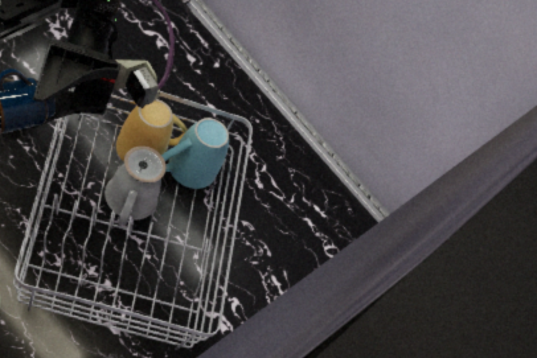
the white cup located at 136,180 width (metres) ... 0.08
the light blue mug located at 205,140 width (metres) ... 0.08
the dark blue mug located at 16,97 depth estimate (metres) ... 1.31
